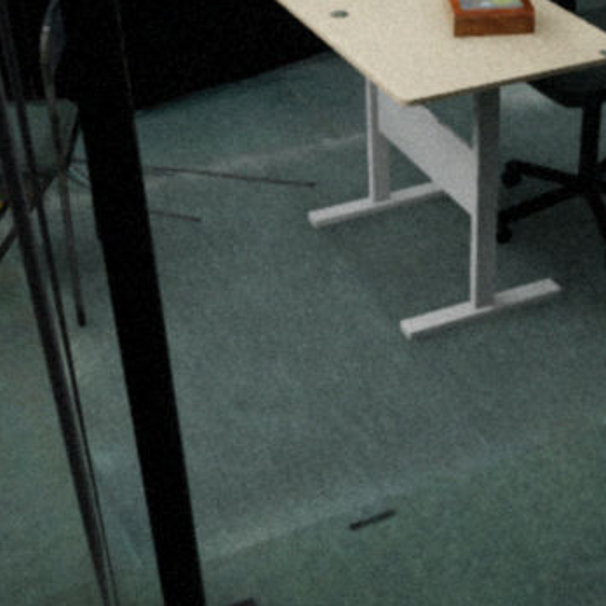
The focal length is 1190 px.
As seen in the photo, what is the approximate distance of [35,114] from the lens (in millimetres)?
3127

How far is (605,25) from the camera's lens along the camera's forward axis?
3225 millimetres

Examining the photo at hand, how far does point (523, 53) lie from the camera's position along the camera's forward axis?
2.701 meters

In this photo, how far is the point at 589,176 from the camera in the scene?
3297 mm

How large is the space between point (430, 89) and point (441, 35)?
1.045 ft

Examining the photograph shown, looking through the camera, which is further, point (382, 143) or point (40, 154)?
point (382, 143)

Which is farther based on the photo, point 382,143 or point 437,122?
point 382,143

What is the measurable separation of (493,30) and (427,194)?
80.5cm

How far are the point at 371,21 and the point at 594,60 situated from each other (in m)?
0.578

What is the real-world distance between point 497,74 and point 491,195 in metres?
0.336

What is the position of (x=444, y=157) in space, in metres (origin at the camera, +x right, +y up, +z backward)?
(0.358, 0.367, -2.986)

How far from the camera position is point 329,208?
3477mm

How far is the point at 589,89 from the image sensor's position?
2873 mm

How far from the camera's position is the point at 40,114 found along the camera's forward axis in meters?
3.127

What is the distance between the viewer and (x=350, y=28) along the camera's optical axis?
2.883 metres

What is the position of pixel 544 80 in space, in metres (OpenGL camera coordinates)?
(0.603, 0.556, -2.933)

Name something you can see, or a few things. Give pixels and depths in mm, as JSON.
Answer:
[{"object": "brown wooden compartment box", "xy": [481, 11], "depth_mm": 2774}]
